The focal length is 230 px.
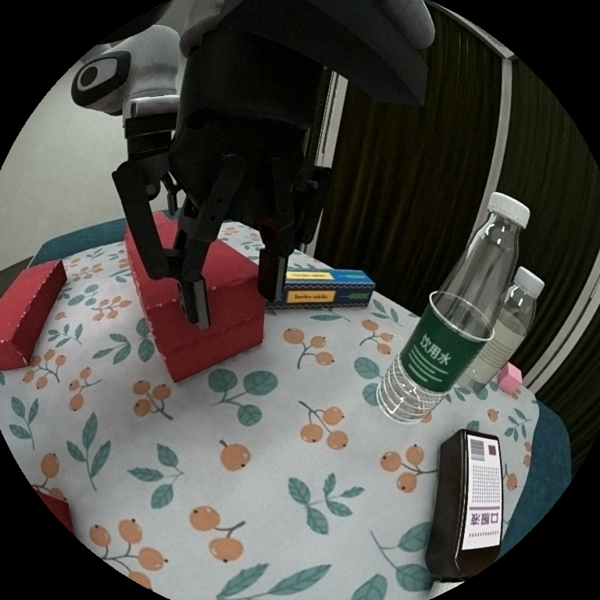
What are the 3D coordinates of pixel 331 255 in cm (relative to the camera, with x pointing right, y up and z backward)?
(9.0, 12.8, -62.7)

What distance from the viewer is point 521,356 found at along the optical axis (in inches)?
13.24

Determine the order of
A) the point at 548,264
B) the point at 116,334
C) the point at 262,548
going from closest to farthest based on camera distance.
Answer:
1. the point at 262,548
2. the point at 116,334
3. the point at 548,264

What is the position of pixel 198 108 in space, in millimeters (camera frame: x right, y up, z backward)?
(-42, 80, -63)

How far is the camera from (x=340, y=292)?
0.336 metres

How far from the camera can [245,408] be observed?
18.8cm

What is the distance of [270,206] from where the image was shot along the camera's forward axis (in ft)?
0.409

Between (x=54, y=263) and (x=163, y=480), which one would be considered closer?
(x=163, y=480)

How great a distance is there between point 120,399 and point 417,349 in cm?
27.8

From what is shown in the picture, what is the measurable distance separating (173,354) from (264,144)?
0.177m

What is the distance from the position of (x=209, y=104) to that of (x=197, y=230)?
0.058 m

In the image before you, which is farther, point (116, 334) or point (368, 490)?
point (116, 334)

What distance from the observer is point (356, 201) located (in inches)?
21.15

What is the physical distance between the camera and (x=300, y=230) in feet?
0.512

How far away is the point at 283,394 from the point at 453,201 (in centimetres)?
73.5

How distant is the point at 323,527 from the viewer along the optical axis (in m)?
0.105

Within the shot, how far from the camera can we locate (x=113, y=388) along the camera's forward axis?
162mm
